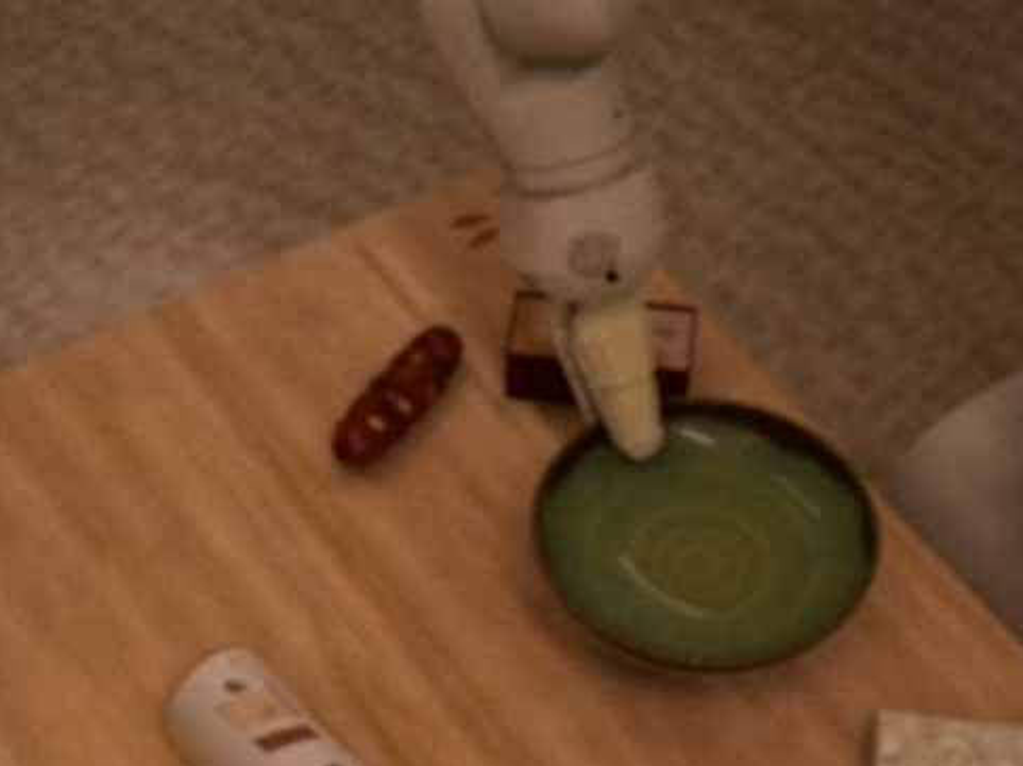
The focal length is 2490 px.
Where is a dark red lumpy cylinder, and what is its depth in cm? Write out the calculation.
Position in the image: (408, 380)
Edges: (375, 374), (422, 421)
Size in pixels = √((422 - 375)² + (421 - 374)²) = 66 px
Physical size ≈ 4.3 cm
Depth = focal length × physical size / size in pixels = 2490 × 4.3 / 66 = 162.2 cm
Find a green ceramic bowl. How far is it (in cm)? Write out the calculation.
Position in the image: (707, 534)
Edges: (532, 537), (881, 537)
Size in pixels = 881 - 532 = 349 px
Physical size ≈ 20.1 cm
Depth = focal length × physical size / size in pixels = 2490 × 20.1 / 349 = 143.4 cm
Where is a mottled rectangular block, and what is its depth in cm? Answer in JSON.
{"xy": [939, 760], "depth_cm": 139.9}
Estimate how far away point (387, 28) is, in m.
2.580
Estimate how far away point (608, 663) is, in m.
1.484
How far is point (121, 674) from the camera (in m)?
1.486
